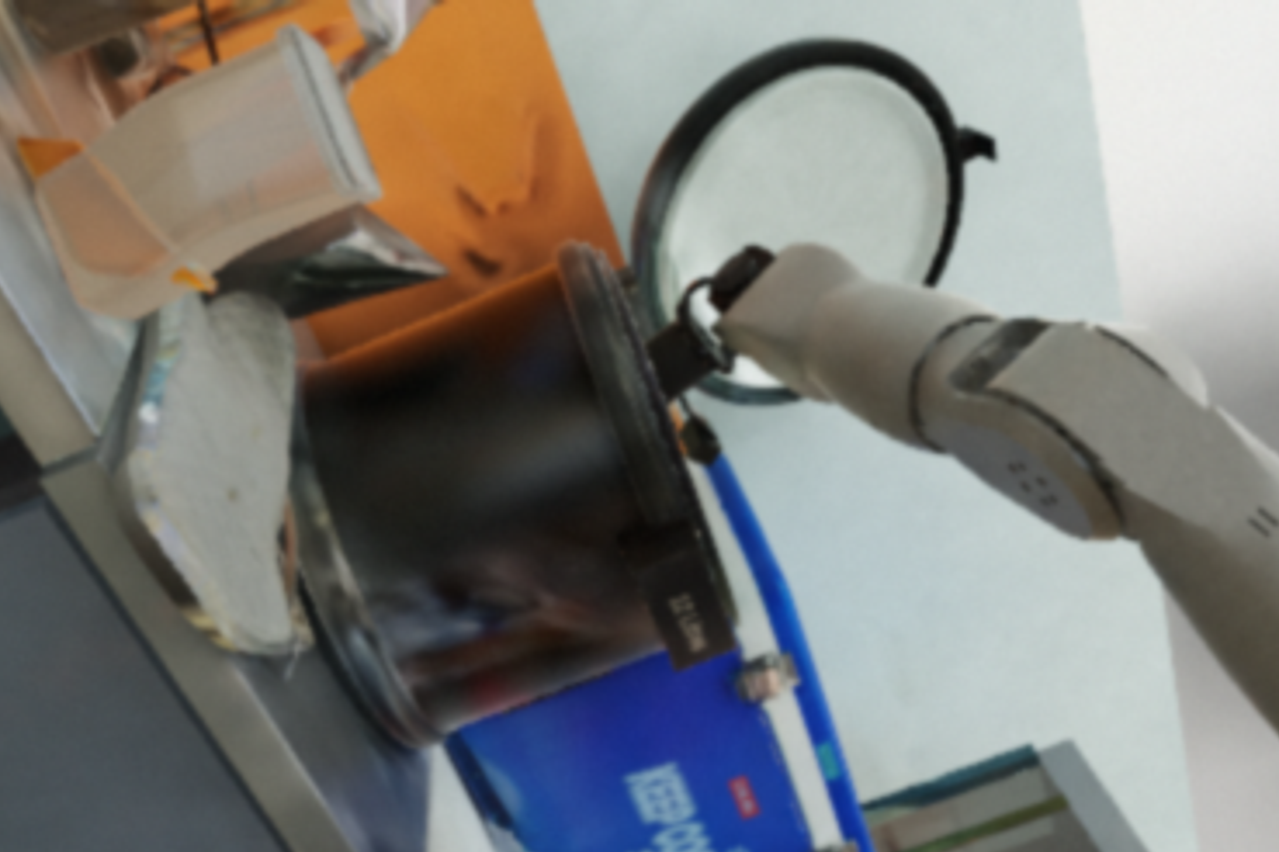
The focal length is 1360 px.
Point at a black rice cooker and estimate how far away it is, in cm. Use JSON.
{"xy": [538, 524], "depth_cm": 106.8}
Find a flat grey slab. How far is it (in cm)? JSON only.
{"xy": [220, 524], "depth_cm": 85.0}
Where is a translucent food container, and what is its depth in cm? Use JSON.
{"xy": [168, 192], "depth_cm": 82.0}
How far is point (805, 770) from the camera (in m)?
1.46
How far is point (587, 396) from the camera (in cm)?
106.5
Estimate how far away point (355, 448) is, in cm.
109.1
